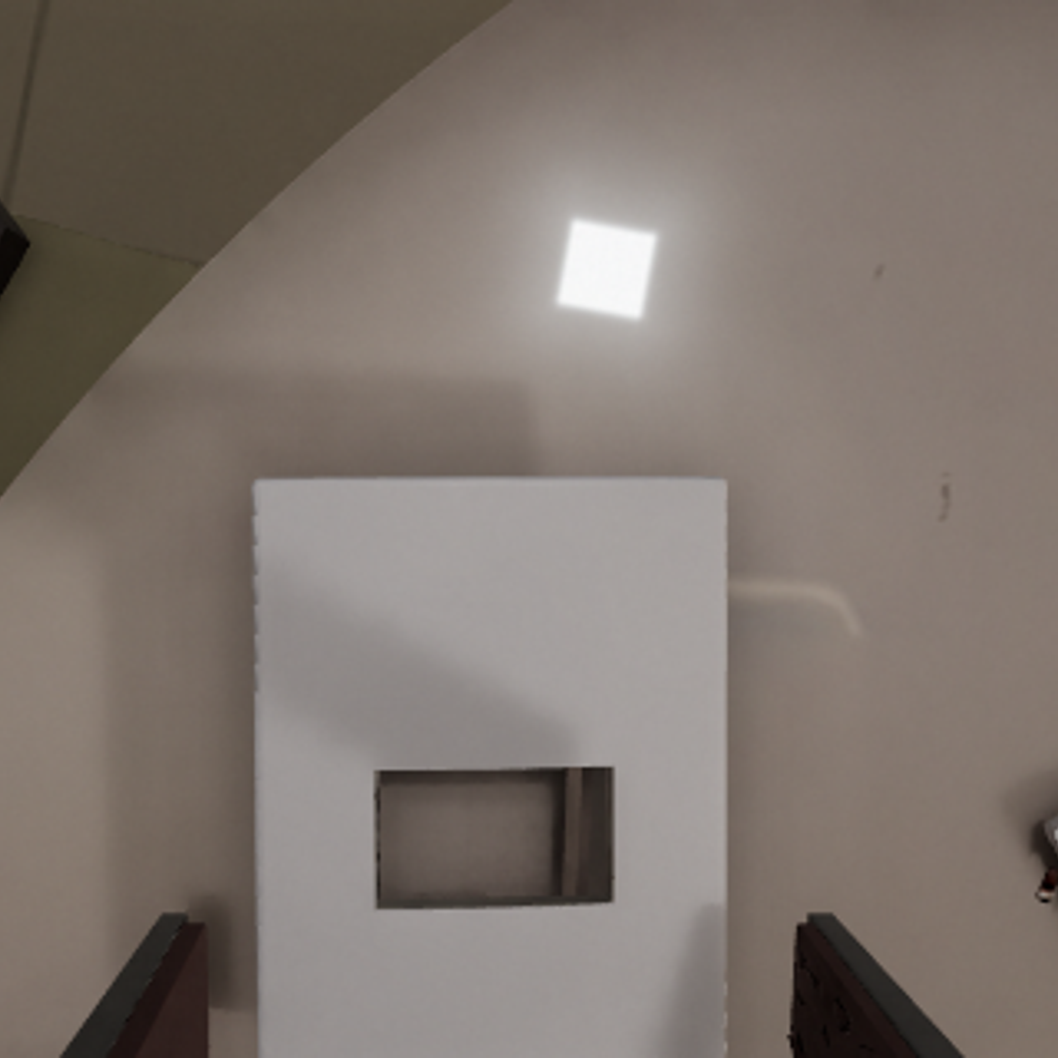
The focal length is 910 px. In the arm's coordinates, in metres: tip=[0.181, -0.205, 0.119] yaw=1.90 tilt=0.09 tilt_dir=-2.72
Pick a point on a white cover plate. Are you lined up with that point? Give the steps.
White cover plate: at (600, 623)
Spot straight below the gripper: (484, 840)
Gap right in the image ≈ 0.018 m
Gap up in the image ≈ 0.048 m
Image right, in the arm's axes = (cos(yaw), sin(yaw)) = (cos(1.90), sin(1.90)) = (-0.323, 0.946)
Image up, in the arm's axes = (-sin(yaw), cos(yaw)) = (-0.946, -0.323)
Move = gap right × image right + gap up × image up = 0.018 × (-0.323, 0.946) + 0.048 × (-0.946, -0.323) = (-0.051, 0.002) m
New position = tip + move = (0.181, -0.205) + (-0.051, 0.002) = (0.130, -0.203) m
Length of the move = √((-0.051)² + 0.002²) = 0.051 m
Lined up (within 0.02 m)? 0.051 ≥ 0.02, so no
